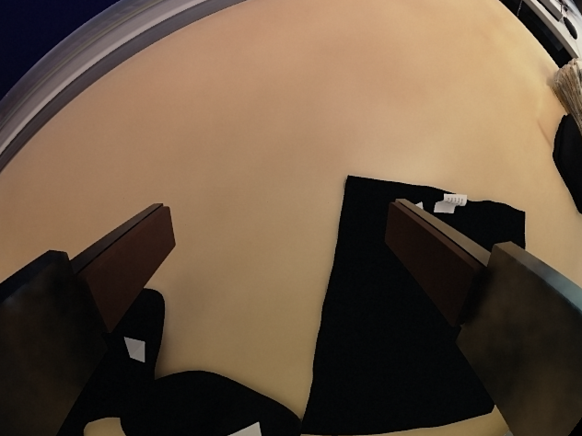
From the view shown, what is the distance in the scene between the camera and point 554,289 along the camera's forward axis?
2.3 centimetres

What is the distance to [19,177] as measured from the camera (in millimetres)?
256

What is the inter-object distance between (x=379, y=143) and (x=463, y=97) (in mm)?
196

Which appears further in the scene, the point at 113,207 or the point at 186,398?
the point at 113,207

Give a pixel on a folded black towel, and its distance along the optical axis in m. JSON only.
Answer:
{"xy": [555, 144], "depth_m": 0.310}

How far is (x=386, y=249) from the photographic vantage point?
0.26 m

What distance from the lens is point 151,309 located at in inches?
9.35

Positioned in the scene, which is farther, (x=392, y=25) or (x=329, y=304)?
(x=392, y=25)

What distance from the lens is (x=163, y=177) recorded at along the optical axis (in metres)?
0.27

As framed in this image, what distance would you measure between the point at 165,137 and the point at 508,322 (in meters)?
0.33

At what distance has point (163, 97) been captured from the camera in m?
0.29

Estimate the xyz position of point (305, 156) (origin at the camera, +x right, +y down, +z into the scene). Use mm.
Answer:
(16, -68, 281)

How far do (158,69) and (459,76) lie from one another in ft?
1.57

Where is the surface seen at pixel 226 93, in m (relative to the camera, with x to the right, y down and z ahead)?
(-0.081, -0.157, 0.291)

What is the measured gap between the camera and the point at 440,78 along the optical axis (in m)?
0.32

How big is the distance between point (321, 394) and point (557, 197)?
0.52 metres

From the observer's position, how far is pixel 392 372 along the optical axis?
0.791 feet

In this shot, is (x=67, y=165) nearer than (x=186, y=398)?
No
